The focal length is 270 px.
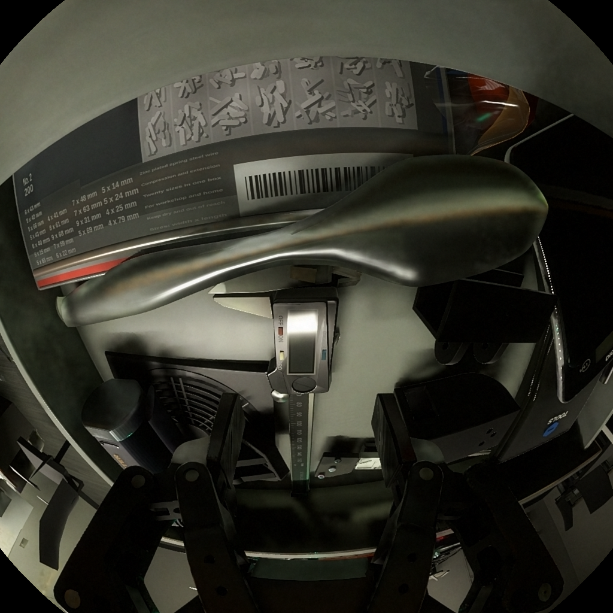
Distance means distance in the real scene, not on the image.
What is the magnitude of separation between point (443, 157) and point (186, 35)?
2.81 inches

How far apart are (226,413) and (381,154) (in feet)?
0.363

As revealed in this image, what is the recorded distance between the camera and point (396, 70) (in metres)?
0.065

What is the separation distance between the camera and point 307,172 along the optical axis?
0.274 feet

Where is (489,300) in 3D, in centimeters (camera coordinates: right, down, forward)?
(8.2, -0.3, 10.1)

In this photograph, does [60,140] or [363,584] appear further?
[60,140]

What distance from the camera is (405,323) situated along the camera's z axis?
147 mm

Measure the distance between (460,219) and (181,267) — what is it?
87 mm

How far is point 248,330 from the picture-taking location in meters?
0.147

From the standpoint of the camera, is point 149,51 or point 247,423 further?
point 247,423

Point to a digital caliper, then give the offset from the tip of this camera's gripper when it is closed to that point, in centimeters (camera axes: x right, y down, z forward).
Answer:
(307,351), offset (-0.1, -2.1, 1.8)

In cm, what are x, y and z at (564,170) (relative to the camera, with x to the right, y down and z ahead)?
(13.4, -7.0, 8.0)

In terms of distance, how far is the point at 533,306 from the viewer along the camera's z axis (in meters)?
0.103

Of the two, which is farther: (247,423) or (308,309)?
(247,423)

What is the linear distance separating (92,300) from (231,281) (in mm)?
72

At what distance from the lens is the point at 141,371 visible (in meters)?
0.157

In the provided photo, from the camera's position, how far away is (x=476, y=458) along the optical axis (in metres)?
0.226

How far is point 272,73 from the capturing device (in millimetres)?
67
